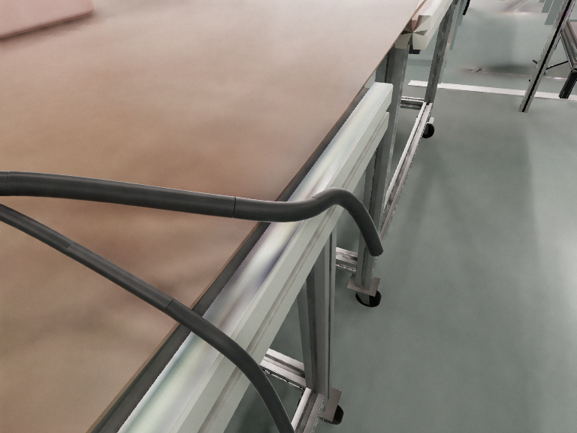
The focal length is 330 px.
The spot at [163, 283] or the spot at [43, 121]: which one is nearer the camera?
the spot at [163, 283]
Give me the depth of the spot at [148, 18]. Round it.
about 51 cm
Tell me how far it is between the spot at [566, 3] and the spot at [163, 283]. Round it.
about 197 cm
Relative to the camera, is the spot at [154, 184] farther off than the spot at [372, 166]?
no
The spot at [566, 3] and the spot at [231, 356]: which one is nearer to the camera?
the spot at [231, 356]
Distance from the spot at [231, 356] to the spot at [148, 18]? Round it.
about 57 cm
